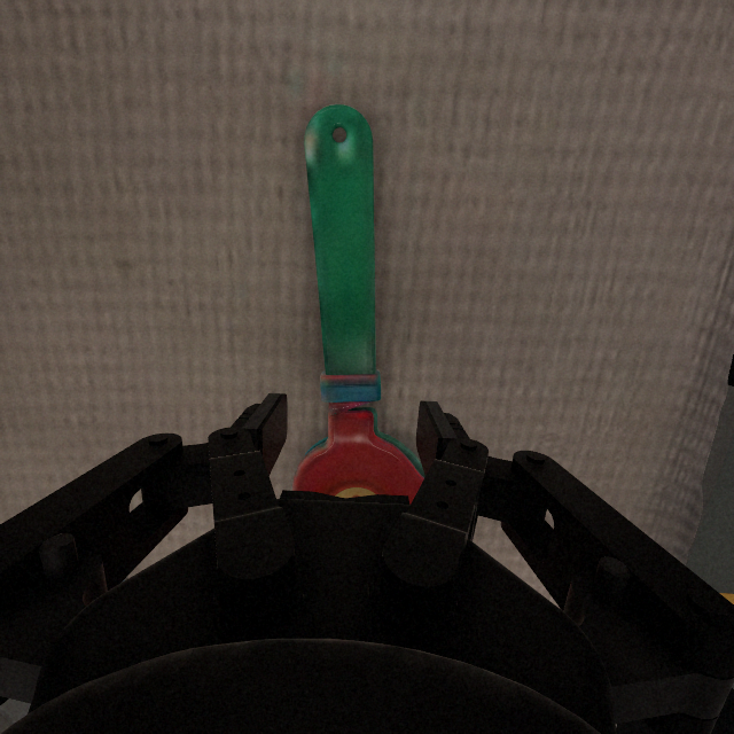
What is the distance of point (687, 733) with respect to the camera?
0.200ft

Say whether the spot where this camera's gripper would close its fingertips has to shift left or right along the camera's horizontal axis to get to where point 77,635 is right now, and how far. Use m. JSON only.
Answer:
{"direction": "left", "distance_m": 0.035}

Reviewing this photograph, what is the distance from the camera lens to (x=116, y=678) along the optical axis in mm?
27

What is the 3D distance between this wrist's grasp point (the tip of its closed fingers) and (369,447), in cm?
4.4

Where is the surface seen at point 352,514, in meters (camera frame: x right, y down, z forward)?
(-0.003, 0.033, 0.080)

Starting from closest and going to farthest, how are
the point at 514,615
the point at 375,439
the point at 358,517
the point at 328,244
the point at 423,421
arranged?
the point at 514,615
the point at 358,517
the point at 423,421
the point at 328,244
the point at 375,439

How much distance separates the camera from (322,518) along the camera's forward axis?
0.078 metres

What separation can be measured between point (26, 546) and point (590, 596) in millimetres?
106

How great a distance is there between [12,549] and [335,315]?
0.448 feet

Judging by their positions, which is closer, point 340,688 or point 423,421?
point 340,688

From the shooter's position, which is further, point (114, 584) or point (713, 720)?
point (114, 584)

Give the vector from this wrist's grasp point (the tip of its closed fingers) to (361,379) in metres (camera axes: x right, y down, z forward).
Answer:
(0.004, -0.017, 0.031)

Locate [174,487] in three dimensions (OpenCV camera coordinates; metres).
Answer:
(-0.055, 0.035, 0.103)

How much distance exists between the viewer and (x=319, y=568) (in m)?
0.066

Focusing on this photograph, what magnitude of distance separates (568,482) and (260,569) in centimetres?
8.1

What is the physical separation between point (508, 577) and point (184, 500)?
88 millimetres

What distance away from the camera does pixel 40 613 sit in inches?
2.42

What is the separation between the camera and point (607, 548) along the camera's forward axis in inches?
2.89

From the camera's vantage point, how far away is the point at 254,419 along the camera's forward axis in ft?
0.409

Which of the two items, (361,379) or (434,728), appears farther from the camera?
(361,379)

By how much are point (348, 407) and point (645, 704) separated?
146 mm

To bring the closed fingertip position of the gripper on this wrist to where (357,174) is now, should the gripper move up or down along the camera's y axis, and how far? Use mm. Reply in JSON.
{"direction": "up", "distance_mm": 108}

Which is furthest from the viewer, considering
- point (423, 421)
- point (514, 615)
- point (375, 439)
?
point (375, 439)

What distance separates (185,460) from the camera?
4.12 inches

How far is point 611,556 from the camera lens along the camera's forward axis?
0.237 feet

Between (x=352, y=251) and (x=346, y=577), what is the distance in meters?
0.140

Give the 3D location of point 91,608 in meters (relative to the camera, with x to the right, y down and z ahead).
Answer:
(-0.043, 0.038, 0.056)
